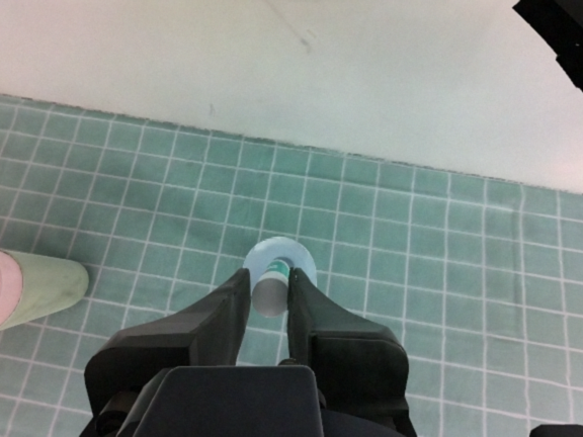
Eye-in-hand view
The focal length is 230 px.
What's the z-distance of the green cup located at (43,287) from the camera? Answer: 21.5 centimetres
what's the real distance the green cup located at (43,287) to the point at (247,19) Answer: 30.1 centimetres
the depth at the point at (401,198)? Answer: 30.8 centimetres
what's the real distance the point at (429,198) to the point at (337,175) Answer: 12.4 centimetres
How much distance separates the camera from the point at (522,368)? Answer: 27.2 centimetres
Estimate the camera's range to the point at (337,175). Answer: 31.2 centimetres
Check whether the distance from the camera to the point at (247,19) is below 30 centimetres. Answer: yes
